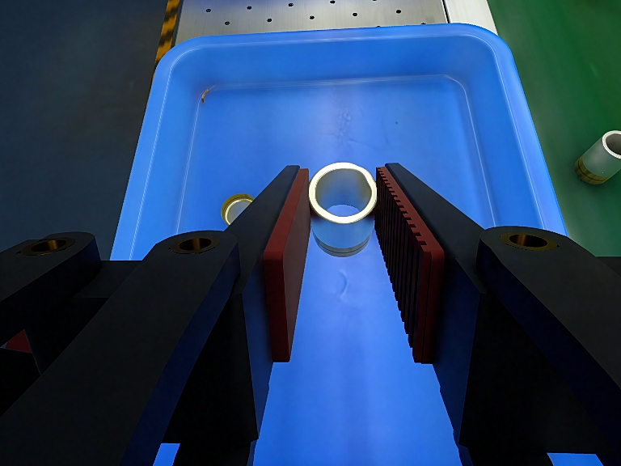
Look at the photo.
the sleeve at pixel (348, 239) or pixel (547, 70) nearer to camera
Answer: That would be the sleeve at pixel (348, 239).
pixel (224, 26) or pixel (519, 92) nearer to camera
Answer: That would be pixel (519, 92).
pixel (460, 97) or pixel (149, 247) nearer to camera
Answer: That would be pixel (149, 247).
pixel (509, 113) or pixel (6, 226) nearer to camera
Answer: That would be pixel (509, 113).
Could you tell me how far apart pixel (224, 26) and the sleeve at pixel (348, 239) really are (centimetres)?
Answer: approx 30.9 cm
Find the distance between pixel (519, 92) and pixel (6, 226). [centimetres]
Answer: About 136.5 cm, straight-line.
